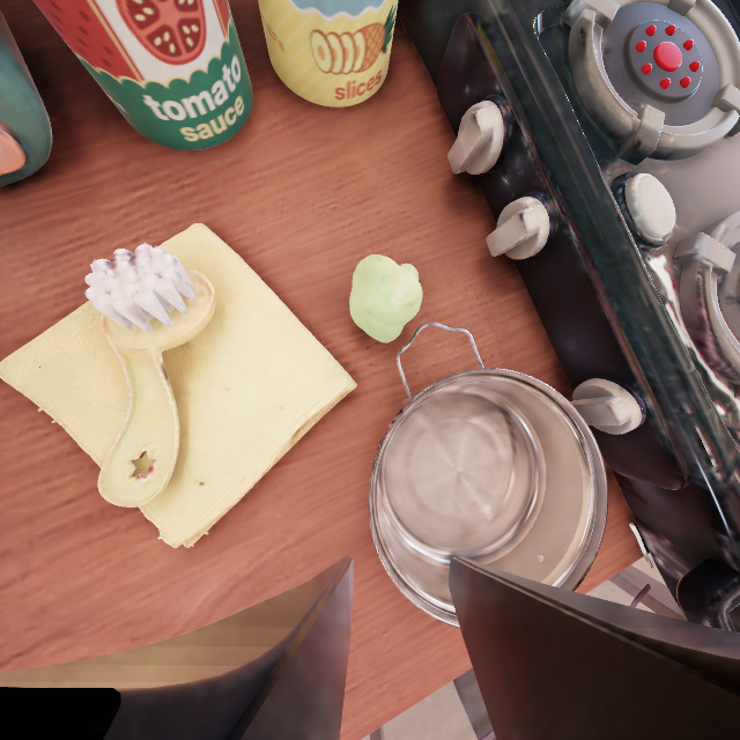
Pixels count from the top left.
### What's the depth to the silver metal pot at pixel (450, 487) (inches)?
approximately 5.2 inches

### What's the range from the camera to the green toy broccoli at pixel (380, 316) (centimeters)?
approximately 10.8 centimeters

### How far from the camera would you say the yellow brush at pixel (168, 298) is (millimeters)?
approximately 92 millimeters

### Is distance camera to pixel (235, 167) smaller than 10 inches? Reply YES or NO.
YES

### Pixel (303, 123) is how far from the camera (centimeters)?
approximately 14.1 centimeters

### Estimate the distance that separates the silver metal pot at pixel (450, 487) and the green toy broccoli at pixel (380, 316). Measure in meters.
approximately 0.091 meters

